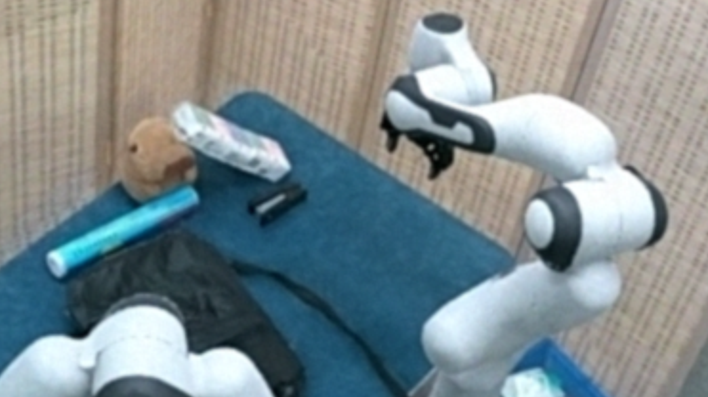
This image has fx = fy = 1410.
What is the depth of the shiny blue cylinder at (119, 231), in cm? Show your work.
True span ≈ 30.0 cm
Opposite edges: (49, 267), (195, 194)
Span in pixels = √((195 - 49)² + (267 - 194)²) = 163 px
Distance from the camera = focal length × true span / span in pixels = 1410 × 30.0 / 163 = 259.5 cm
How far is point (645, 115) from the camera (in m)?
2.936
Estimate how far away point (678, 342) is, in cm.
324.1
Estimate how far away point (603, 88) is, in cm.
296.1
